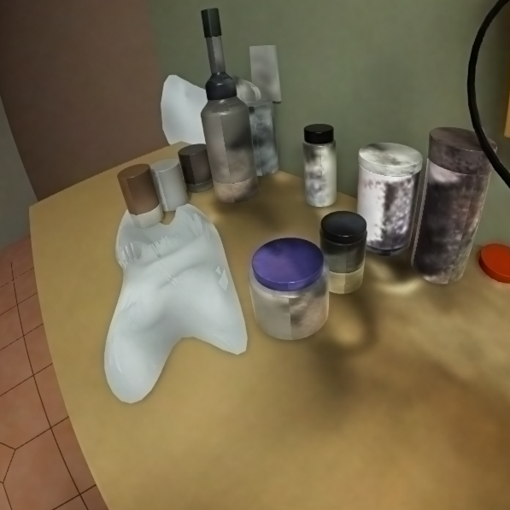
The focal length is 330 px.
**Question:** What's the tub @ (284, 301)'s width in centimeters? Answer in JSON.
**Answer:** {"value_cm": 7.9}

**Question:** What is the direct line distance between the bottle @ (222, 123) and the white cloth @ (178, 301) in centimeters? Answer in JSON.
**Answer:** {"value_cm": 29.1}

